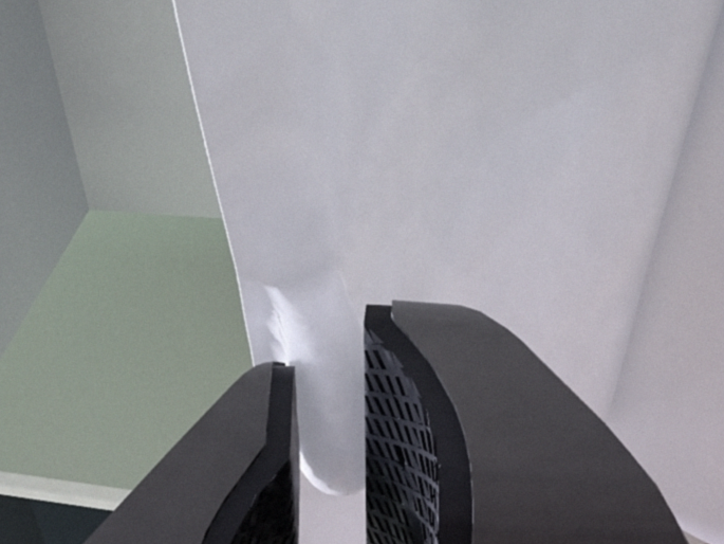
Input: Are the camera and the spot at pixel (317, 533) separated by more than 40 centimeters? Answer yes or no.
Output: No.
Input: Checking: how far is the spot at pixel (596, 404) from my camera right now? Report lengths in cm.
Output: Somewhere near 24.1 centimeters.
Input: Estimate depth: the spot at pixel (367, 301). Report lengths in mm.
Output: 126 millimeters.
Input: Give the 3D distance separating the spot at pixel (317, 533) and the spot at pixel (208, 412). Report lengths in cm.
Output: About 9.0 centimeters, straight-line.
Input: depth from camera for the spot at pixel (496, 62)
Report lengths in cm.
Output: That's 13.4 centimeters.
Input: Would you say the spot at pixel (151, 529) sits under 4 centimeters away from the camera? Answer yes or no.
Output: No.
